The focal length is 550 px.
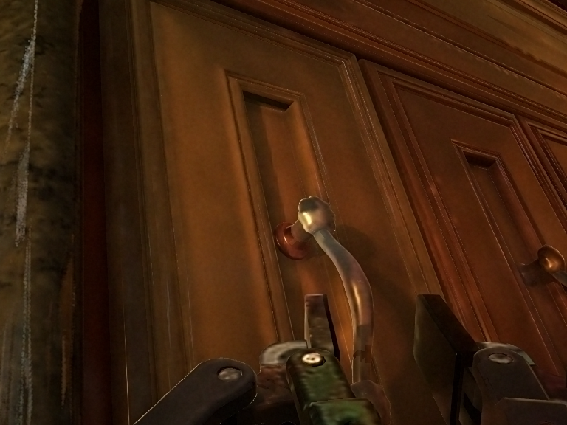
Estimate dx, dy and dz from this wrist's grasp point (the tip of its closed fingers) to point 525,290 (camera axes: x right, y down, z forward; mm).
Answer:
(107, 8, 133)

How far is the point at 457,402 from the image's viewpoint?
13.3 centimetres

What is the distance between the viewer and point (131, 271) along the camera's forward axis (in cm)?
18.1

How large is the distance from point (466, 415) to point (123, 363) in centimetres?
9.9

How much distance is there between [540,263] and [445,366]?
203 millimetres

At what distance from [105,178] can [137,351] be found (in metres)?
0.074

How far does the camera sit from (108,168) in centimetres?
20.9

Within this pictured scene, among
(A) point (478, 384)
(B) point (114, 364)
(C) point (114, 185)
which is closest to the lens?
(A) point (478, 384)

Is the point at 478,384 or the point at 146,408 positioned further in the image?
the point at 146,408

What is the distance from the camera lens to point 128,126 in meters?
0.214

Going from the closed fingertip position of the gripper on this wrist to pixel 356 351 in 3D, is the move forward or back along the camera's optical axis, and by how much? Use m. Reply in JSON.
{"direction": "forward", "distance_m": 0.020}

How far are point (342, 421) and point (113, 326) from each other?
0.107 m

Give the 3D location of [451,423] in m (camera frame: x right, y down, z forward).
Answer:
(0.041, 0.052, 0.134)

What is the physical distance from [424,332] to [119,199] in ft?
0.370

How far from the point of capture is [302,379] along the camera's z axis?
0.372ft

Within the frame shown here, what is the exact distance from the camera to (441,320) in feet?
0.482

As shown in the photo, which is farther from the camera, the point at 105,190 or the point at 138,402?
the point at 105,190

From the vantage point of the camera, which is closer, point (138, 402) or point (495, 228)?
point (138, 402)

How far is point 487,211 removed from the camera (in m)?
0.328

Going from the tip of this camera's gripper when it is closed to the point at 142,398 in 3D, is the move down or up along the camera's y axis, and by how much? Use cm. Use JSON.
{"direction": "down", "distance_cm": 2.0}

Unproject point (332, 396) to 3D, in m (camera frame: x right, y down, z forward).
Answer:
(0.010, 0.036, 0.107)

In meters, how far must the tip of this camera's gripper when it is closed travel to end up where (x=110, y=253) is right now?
0.093

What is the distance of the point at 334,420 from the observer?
9.3 cm

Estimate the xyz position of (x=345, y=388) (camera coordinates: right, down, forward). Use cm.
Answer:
(1.2, 3.5, 11.0)

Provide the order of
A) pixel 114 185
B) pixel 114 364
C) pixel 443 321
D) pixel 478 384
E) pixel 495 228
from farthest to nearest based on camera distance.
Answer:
1. pixel 495 228
2. pixel 114 185
3. pixel 114 364
4. pixel 443 321
5. pixel 478 384

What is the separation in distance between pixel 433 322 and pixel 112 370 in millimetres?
100

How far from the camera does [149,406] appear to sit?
0.160 meters
